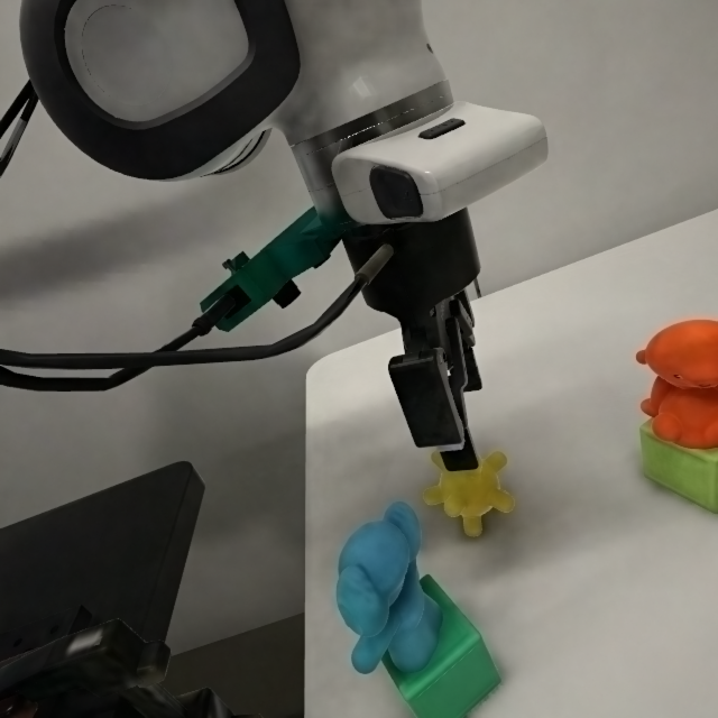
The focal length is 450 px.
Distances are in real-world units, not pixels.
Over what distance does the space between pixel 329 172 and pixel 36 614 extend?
356 millimetres

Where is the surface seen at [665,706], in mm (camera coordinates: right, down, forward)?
(166, 188, 245)

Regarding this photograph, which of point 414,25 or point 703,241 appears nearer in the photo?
point 414,25

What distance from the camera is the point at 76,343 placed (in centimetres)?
72.6

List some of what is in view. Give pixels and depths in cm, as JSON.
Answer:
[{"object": "yellow spiky toy", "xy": [479, 493], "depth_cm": 35.5}, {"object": "green block", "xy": [439, 684], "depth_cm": 25.2}, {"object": "blue toy", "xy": [396, 613], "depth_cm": 23.9}]

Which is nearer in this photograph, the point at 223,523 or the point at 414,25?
the point at 414,25

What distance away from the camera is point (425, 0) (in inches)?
22.46

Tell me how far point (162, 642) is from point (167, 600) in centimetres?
7.7

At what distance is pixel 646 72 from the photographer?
0.632m

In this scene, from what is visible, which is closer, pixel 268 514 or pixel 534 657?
pixel 534 657

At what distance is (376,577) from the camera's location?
0.226 m

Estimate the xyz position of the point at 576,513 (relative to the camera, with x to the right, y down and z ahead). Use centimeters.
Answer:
(17.3, 12.3, 36.1)

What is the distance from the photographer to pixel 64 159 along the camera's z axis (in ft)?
2.000

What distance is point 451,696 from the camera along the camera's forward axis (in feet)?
0.855

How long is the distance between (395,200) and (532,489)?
0.986 ft

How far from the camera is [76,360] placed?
0.153m

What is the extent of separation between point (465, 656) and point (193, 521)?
23.4 centimetres

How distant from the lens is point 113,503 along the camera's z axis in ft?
1.322
